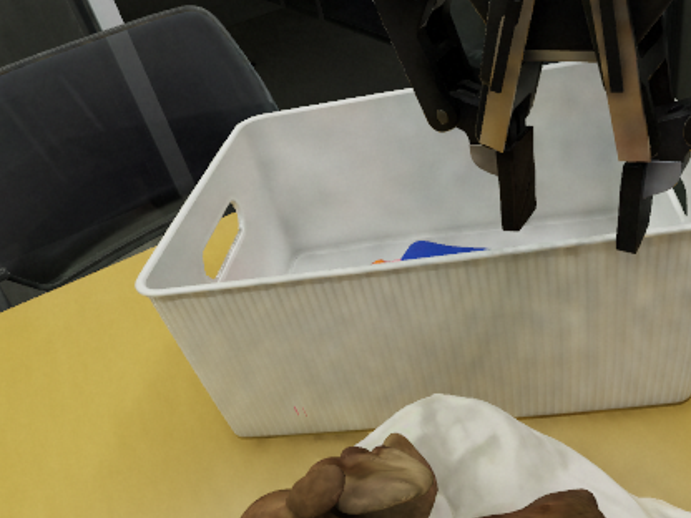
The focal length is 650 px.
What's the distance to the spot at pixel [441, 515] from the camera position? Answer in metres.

Somewhere near 0.273 meters.

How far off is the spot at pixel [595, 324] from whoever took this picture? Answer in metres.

It's 0.398 meters away.

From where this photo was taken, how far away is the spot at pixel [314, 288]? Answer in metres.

Estimated at 0.413 meters.

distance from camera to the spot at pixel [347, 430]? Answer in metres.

It's about 0.497 meters away.

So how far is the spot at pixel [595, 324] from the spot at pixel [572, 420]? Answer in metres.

I'd say 0.093 meters.

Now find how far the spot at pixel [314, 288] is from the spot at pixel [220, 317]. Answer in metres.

The distance is about 0.073 meters.

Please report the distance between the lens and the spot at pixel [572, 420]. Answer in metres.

I'd estimate 0.450 meters.

